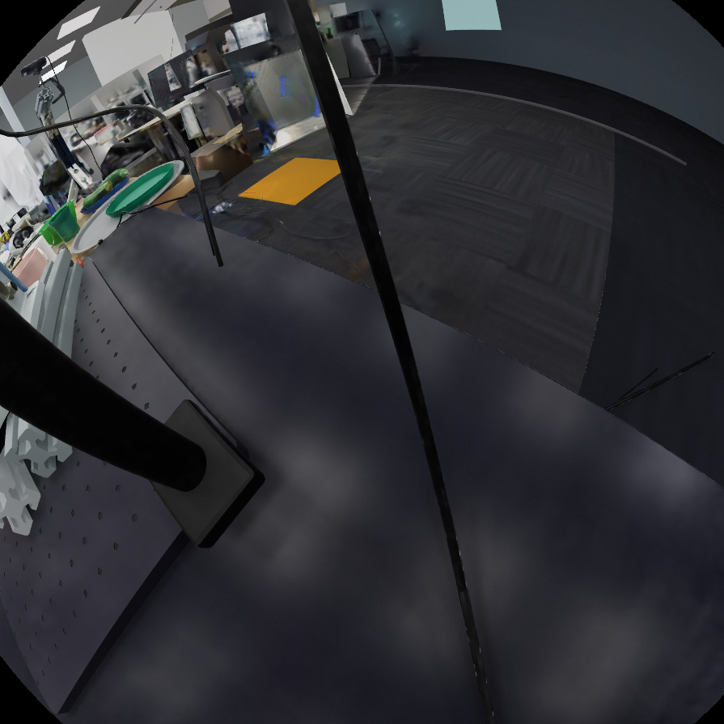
Looking at the green plate near column 154, row 180 and pixel column 99, row 428, the camera sits closer to pixel column 99, row 428.
In this photo, of pixel column 483, row 686 and pixel column 38, row 354, the more distant one is pixel column 483, row 686.
Pixel column 192, row 414 appears at a camera distance of 13.8 centimeters.
The depth of pixel column 145, row 196 is 49.9 centimeters.
Pixel column 95, row 223 sits 55.6 centimeters from the camera.
Measured in 3D, the distance from pixel column 38, row 354 to the green plate near column 154, row 180 is 78.6 centimeters.
The scene depth at pixel column 91, row 209 is 62.2 centimeters.
